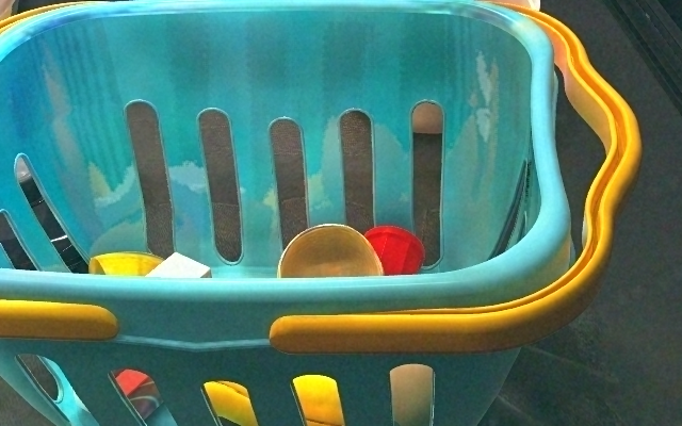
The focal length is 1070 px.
Prompt: Checking: how far is the spot at (546, 11) from my camera right now?
Response: That's 68.7 centimeters.

Prompt: Under 20 centimeters from the camera, the blue basket at (372, 324)? (Y/N)
Response: N.

Prompt: Estimate how far from the lens the spot at (432, 137) is.
Response: Approximately 59.1 centimeters.

Prompt: What is the depth value of the spot at (115, 107)?
Response: Its depth is about 48.1 centimeters.

Prompt: Along the viewing direction, how far away is the spot at (233, 394)?
Response: I'd estimate 41.7 centimeters.

